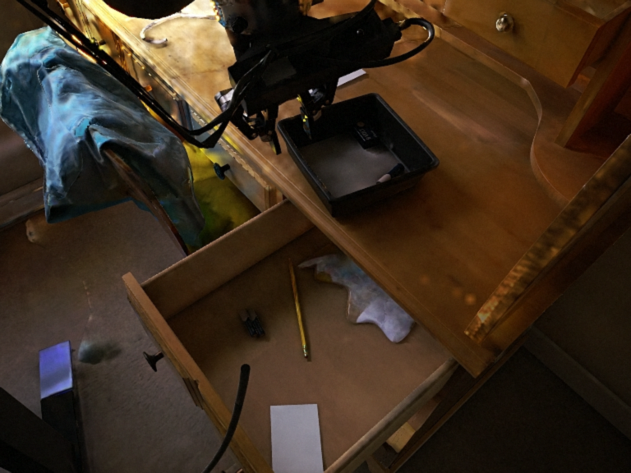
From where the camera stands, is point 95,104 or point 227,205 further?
point 227,205

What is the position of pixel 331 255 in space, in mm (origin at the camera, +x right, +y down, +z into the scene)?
(26, 31, 788)

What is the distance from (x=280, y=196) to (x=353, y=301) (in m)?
0.199

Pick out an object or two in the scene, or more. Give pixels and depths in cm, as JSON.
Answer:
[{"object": "block battery", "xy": [365, 130], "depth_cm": 72.8}, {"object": "wooden chair", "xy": [135, 185], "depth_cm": 67.5}]

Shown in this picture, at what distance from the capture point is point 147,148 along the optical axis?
0.701 meters

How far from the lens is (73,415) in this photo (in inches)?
44.80

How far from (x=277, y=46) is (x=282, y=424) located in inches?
18.48

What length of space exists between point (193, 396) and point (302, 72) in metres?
0.435

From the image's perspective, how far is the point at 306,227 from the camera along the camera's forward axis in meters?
0.821

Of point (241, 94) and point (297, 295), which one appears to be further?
point (297, 295)

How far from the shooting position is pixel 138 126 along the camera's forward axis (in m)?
0.725

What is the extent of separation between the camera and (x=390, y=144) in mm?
727

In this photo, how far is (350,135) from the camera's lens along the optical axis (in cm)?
74.6

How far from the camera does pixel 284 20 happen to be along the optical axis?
40.4 cm

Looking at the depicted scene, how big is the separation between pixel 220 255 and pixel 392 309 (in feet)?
0.882

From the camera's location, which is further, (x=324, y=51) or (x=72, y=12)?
(x=72, y=12)

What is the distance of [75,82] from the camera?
2.321ft

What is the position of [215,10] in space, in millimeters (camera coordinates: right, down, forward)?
(-84, -191, 411)
